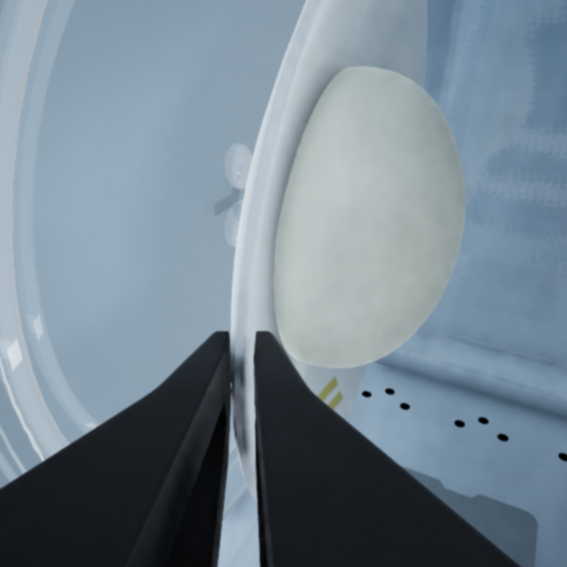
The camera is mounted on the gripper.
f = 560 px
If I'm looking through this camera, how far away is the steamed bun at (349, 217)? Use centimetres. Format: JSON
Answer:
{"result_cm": 12.8}
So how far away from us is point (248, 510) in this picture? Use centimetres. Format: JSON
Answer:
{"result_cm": 24.2}
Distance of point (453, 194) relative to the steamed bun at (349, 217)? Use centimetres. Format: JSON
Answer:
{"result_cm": 3.2}
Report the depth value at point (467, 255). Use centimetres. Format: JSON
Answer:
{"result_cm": 30.7}
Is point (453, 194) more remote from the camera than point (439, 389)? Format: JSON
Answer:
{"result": false}
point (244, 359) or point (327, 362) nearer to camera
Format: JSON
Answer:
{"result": "point (244, 359)"}
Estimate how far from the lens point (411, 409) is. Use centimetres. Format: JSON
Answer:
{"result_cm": 30.9}
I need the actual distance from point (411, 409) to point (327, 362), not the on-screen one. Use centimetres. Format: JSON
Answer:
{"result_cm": 17.2}
